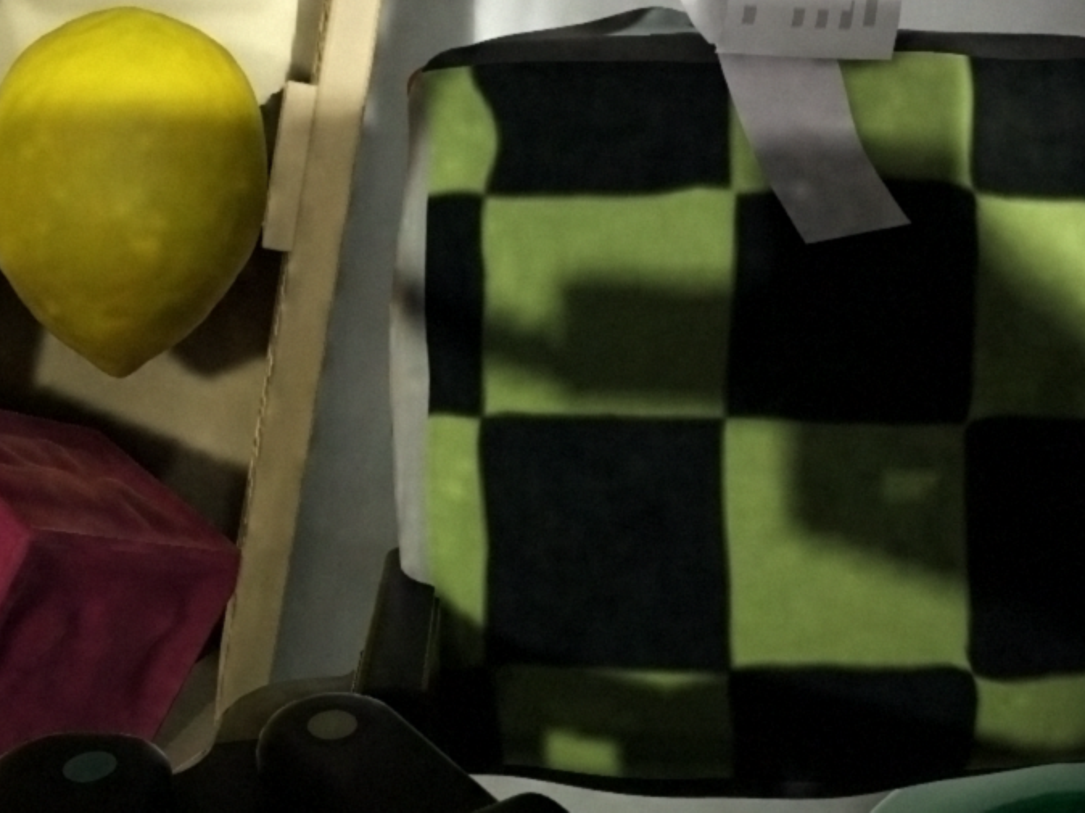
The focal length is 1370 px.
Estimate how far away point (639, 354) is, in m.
0.140
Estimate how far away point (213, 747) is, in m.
0.121
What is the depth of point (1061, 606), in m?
0.142
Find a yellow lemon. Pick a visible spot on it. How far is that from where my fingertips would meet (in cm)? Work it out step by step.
Where the fingertips would meet: at (760, 589), depth ≈ 16.8 cm
Yellow lemon: at (148, 177), depth ≈ 23.4 cm
Forward = object depth - fingertip depth = 23.4 - 16.8 = 6.6 cm
Right of the fingertips ≈ -9.2 cm
Down from the fingertips ≈ -5.8 cm
Distance = √(forward² + right² + down²) = √(6.6² + (-9.2)² + (-5.8)²) = 12.7 cm
